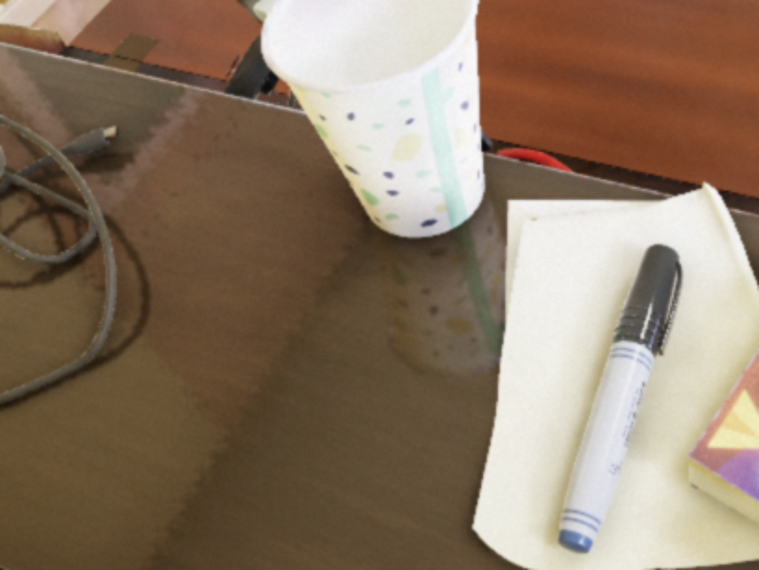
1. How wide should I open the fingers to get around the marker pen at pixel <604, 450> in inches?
roughly 0.7 inches
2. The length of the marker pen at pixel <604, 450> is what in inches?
roughly 3.4 inches
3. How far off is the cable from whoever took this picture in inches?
roughly 19.0 inches
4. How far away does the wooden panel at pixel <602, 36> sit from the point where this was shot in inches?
roughly 34.3 inches
